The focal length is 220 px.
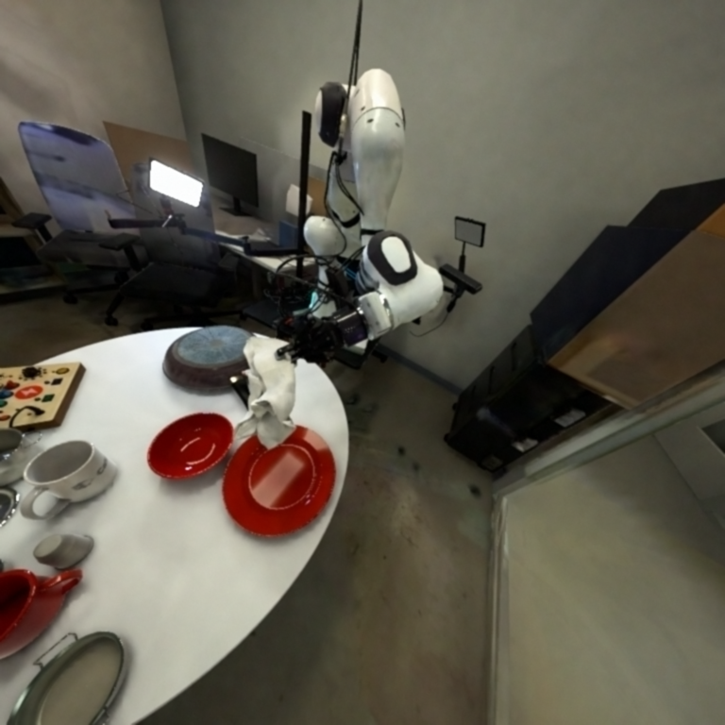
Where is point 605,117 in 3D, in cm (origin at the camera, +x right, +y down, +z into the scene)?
(112.4, -113.3, 100.2)

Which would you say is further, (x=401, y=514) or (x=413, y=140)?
(x=413, y=140)

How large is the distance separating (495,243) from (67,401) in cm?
202.0

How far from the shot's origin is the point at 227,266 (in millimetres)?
1399

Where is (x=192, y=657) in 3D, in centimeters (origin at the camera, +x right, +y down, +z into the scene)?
(-26.8, 46.4, 34.0)

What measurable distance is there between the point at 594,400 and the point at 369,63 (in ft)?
7.25

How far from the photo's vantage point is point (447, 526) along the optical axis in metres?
1.25

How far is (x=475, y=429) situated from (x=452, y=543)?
64.0 centimetres

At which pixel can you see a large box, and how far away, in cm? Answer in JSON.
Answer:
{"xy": [601, 311], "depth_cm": 79.7}

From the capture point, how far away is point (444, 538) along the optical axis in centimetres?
119.8

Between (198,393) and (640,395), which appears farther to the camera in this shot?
(640,395)

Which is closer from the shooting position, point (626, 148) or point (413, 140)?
point (626, 148)

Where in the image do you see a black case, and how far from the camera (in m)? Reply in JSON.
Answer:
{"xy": [511, 421], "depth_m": 1.230}

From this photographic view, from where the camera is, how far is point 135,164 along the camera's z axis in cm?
120.6

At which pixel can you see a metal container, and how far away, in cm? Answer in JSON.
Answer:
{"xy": [61, 684], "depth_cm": 30.0}

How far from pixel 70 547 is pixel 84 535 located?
5.6cm

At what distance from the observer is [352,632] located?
2.865 feet

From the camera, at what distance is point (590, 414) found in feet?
3.35

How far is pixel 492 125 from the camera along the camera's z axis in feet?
3.85

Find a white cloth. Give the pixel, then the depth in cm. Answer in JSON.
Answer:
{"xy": [277, 410], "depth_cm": 34.9}

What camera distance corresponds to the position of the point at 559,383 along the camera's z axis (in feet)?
3.34
